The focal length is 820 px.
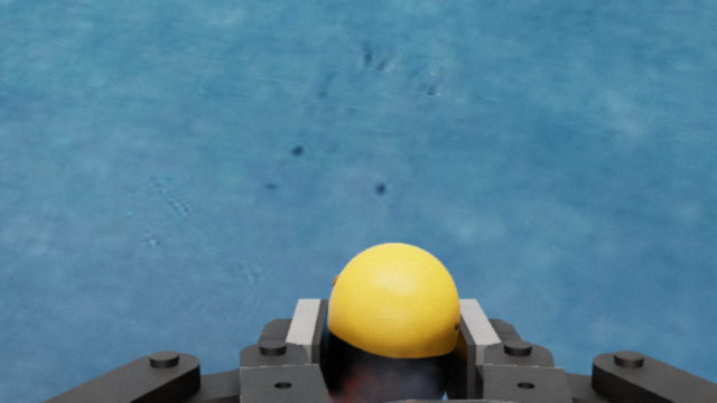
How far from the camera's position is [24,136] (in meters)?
0.55

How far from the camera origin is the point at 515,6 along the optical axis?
637 mm

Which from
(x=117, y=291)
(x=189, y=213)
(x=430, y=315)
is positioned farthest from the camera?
(x=189, y=213)

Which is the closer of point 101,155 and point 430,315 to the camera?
point 430,315

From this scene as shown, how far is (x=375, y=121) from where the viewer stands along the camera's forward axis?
22.28 inches

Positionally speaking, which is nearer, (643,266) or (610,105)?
(643,266)

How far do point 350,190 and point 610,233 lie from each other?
6.53 inches

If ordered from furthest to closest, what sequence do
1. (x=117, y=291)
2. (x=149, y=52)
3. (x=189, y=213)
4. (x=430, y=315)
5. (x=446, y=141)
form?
1. (x=149, y=52)
2. (x=446, y=141)
3. (x=189, y=213)
4. (x=117, y=291)
5. (x=430, y=315)

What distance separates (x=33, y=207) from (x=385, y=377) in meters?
0.41

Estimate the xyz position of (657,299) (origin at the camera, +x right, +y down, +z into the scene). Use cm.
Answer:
(17.8, 5.8, 49.1)

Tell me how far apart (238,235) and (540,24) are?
0.29m

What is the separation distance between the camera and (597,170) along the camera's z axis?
1.790 ft

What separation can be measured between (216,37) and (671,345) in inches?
14.78

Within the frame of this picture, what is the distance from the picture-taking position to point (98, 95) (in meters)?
0.57

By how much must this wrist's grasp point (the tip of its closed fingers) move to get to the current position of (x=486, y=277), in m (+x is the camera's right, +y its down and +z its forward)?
(0.071, 0.012, 0.310)

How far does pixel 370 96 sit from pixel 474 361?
436mm

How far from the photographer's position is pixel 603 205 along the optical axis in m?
0.53

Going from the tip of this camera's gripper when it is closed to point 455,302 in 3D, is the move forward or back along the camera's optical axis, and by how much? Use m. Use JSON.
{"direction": "back", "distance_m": 0.027}

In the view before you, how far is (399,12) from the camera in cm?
62.9

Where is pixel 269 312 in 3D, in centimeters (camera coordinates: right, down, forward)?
(-5.2, 6.5, 47.9)

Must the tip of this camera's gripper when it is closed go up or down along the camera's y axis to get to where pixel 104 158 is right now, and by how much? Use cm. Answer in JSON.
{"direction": "up", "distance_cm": 6.2}

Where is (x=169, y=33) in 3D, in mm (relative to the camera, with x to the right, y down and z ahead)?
(-140, -125, 611)

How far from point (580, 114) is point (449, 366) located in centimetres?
43.1

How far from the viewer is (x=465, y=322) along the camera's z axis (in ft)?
0.56

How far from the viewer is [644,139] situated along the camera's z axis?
0.56m

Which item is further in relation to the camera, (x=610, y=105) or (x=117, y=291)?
(x=610, y=105)

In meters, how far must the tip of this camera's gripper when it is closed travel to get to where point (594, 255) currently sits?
0.35
